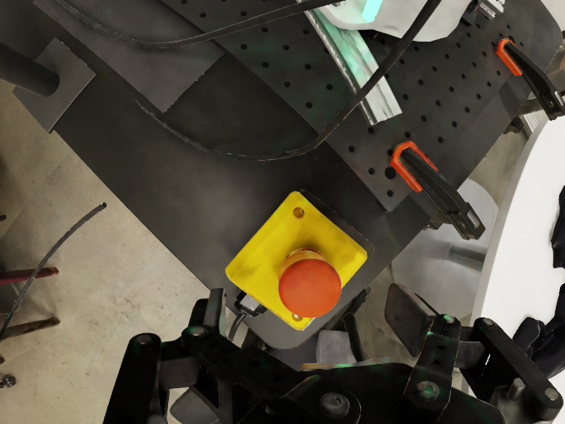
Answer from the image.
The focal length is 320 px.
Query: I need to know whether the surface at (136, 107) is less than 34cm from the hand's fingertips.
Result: Yes
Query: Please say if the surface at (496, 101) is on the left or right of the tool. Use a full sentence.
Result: To grasp the surface at (496, 101), the jaws have to slide right.
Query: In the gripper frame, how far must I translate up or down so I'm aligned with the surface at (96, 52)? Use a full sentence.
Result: In the wrist view, the vertical jog that puts the tool tip in line with the surface at (96, 52) is 17.8cm up.
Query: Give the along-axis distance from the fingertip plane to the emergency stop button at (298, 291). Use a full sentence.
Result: The forward distance from the fingertips along the approach axis to the emergency stop button at (298, 291) is 0.8cm.
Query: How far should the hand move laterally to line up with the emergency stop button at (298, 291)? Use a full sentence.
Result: The TCP must translate sideways to align with the emergency stop button at (298, 291), by 0.2cm to the left.
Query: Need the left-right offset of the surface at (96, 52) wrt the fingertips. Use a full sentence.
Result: To line the gripper up with the surface at (96, 52), it needs to move 17.5cm to the left.
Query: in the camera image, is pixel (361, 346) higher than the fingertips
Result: No.
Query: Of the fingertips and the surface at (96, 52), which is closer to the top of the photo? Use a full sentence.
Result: The surface at (96, 52) is closer to the top edge than the fingertips.
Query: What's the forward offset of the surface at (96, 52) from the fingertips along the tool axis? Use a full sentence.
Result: In the gripper's forward direction, the gap from the tips to the surface at (96, 52) measures 14.3cm.
